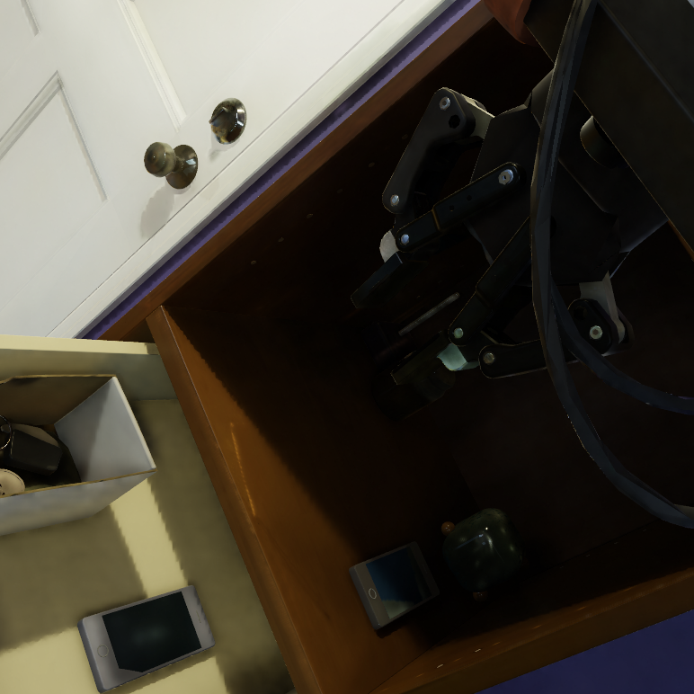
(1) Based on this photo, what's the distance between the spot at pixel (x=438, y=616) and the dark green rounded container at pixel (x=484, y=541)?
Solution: 8.1 cm
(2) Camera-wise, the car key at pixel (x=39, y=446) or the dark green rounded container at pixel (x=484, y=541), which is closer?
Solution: the car key
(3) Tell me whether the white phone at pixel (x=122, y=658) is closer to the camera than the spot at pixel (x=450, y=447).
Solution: yes
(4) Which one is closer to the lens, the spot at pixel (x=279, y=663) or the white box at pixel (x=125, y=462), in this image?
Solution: the white box at pixel (x=125, y=462)
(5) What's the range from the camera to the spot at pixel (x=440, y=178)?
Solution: 34.3 cm
